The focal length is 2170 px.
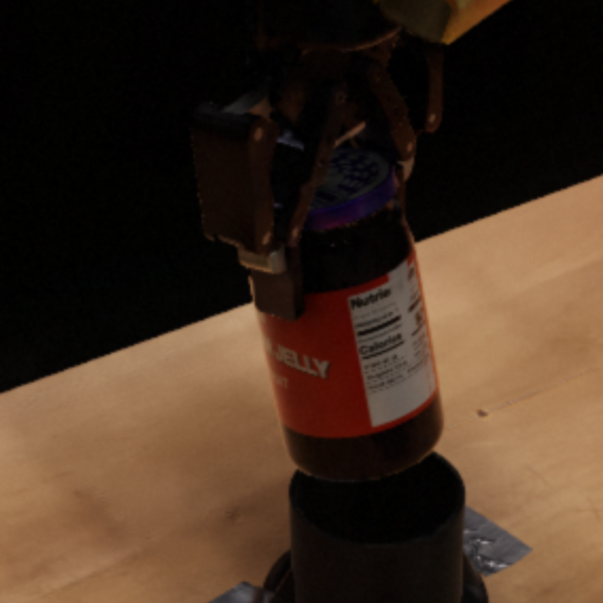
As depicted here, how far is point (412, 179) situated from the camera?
1641mm

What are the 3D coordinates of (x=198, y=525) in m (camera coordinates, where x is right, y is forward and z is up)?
(-0.050, 1.055, -0.108)

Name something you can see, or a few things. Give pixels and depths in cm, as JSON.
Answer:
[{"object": "jar", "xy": [359, 353], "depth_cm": 90.5}, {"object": "black round holder", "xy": [374, 595], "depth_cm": 95.8}]

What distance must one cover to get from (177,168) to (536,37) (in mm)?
300

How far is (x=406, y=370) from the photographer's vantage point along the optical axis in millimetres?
918

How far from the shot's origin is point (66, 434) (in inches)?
43.77

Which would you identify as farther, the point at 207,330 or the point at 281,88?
the point at 207,330

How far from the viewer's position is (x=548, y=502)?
42.29 inches

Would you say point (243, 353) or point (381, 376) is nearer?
point (381, 376)

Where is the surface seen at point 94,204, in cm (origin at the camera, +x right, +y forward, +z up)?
(-14.0, 148.1, 6.6)

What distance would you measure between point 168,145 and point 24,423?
0.40 metres

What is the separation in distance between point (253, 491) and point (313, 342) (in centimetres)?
19.1

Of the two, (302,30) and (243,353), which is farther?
(243,353)

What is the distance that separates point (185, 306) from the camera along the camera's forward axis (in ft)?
5.12

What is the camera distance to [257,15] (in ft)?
2.73

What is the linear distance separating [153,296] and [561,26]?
36.6 cm

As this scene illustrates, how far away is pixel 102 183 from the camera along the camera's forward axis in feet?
4.84

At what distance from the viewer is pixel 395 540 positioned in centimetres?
103.7
